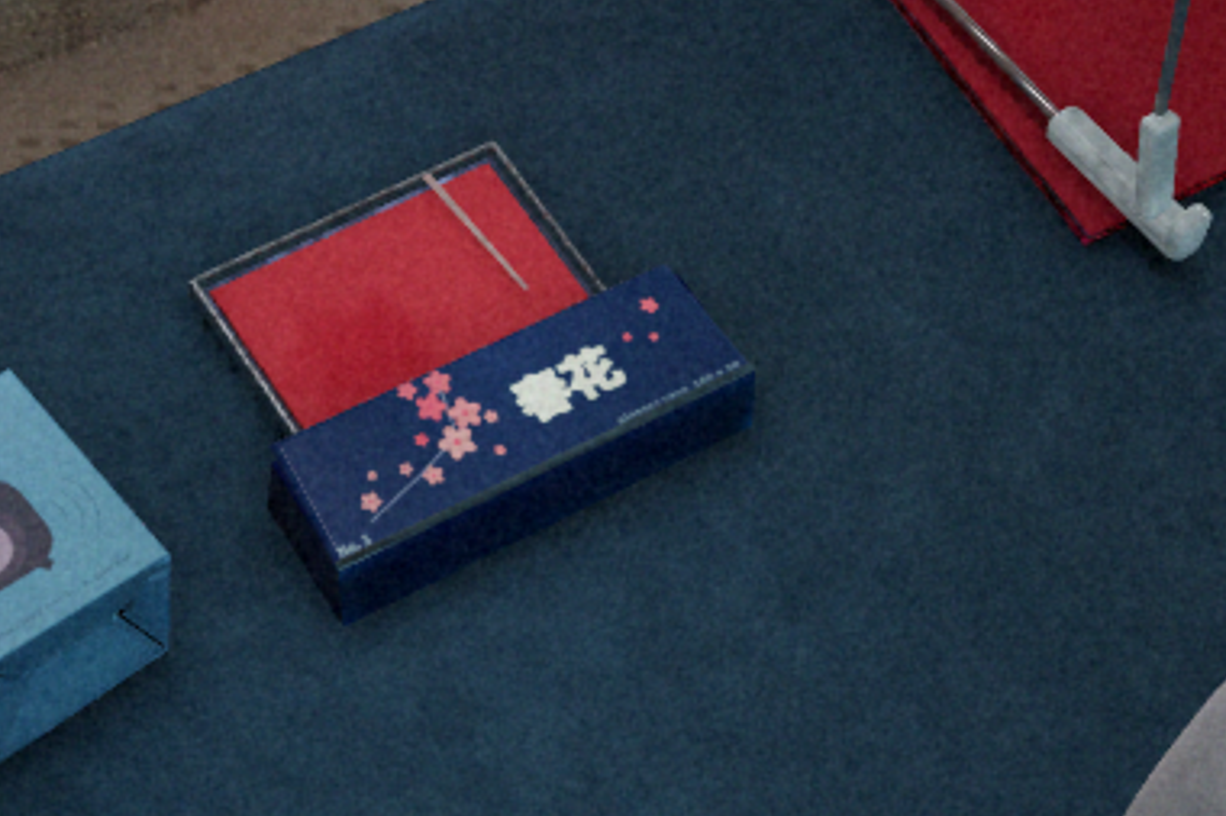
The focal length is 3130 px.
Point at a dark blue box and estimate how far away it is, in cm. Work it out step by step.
Pixel: (356, 527)
Opposite edges: (290, 544), (722, 331)
Apparent span = sqrt((722 - 290)^2 + (544 - 331)^2) = 482 px
Physical span ≈ 16.7 cm
Depth = focal length * physical span / apparent span = 3130 * 16.7 / 482 = 108.4 cm
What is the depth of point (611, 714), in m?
1.04
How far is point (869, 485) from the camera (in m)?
1.09
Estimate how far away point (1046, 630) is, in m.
1.07
